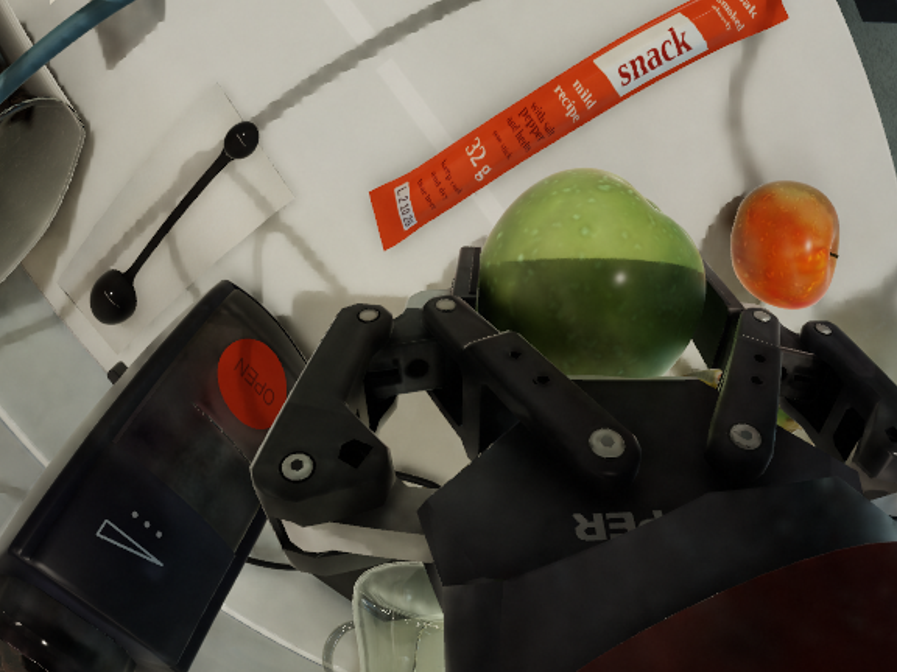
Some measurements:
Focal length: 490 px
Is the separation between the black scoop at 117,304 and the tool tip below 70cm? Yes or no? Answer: yes
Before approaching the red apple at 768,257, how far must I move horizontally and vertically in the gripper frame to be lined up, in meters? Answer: right 0.102m, down 0.013m
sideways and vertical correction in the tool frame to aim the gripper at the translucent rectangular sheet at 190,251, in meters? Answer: left 0.229m, down 0.028m
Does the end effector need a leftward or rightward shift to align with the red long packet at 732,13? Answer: right
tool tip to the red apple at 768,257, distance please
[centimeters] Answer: ~11.1cm
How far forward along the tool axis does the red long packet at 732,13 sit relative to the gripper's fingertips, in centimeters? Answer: ~8.7cm
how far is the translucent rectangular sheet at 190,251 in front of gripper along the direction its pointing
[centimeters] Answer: ~10.2cm
